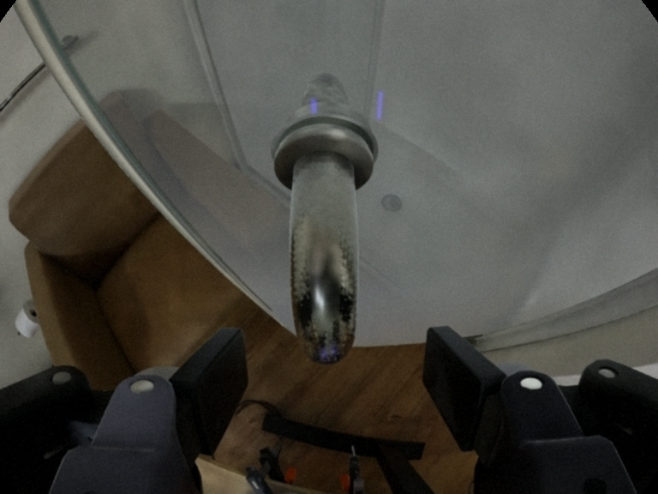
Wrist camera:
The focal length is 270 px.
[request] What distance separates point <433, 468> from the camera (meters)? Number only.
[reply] 0.902
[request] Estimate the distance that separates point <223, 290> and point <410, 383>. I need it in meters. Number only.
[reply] 0.887
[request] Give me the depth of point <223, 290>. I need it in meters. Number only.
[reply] 0.769
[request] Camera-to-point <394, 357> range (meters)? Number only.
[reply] 1.132
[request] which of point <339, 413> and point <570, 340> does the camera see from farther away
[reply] point <339, 413>
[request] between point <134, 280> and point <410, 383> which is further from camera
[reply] point <410, 383>
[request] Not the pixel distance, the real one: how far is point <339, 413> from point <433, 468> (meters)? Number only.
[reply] 0.540
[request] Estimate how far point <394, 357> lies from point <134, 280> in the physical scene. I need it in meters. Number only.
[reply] 1.087
